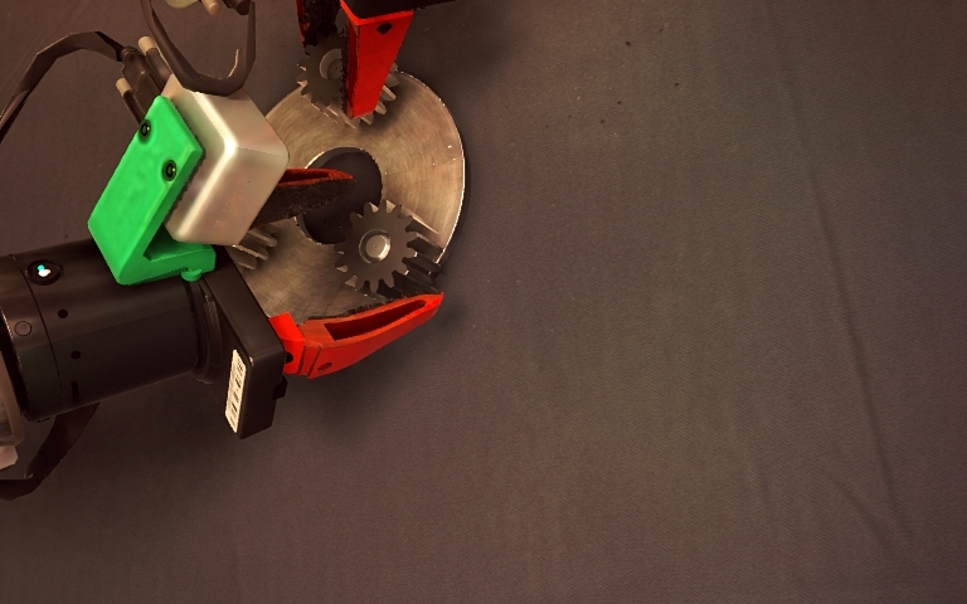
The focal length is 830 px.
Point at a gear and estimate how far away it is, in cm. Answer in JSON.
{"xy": [359, 273], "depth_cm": 36.0}
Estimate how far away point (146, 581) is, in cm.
41.1
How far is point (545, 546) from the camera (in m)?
0.338
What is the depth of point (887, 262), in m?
0.312
